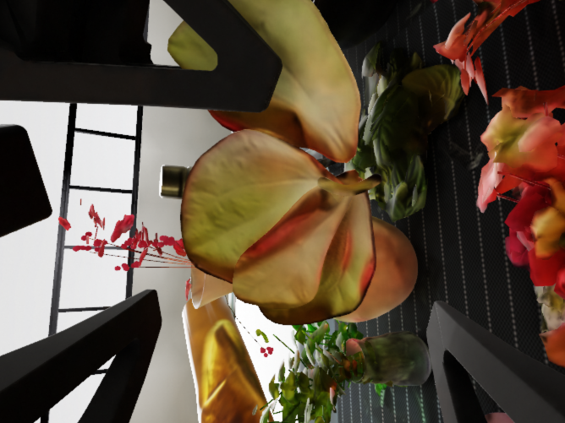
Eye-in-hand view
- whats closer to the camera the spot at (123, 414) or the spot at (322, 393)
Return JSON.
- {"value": "spot at (123, 414)"}
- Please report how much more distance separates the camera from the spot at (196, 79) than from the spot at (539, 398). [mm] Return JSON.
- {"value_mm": 40}
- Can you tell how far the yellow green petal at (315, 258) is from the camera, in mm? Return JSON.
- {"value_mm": 112}
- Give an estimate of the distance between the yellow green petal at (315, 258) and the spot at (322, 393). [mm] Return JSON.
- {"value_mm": 205}
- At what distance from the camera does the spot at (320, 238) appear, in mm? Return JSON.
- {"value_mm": 110}
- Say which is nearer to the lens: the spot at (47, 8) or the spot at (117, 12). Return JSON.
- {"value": "spot at (47, 8)"}
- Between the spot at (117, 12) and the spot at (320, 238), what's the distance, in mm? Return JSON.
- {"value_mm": 98}
